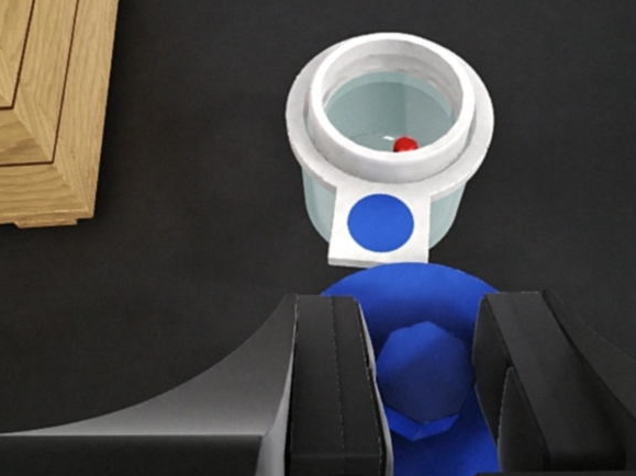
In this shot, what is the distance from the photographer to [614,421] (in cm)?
7.6

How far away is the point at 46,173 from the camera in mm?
201

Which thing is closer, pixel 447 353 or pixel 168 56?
pixel 447 353

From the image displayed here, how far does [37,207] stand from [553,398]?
18.7cm

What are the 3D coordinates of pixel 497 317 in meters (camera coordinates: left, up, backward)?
(-0.029, -0.013, -0.102)

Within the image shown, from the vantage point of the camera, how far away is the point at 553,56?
10.18 inches

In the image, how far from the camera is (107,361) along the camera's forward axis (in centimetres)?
20.8

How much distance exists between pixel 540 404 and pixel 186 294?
15.4 centimetres

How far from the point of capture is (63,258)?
0.225 meters

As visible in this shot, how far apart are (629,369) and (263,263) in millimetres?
151

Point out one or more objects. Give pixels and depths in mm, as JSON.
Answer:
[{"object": "jar", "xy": [428, 95], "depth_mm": 210}]

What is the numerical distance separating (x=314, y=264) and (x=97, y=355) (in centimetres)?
7.6

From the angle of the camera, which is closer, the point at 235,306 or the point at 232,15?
the point at 235,306

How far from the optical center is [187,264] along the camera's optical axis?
22.2cm

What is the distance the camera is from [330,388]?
77 millimetres

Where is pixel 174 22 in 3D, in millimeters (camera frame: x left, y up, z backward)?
(60, 91, -273)

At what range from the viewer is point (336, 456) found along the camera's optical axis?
2.57 inches
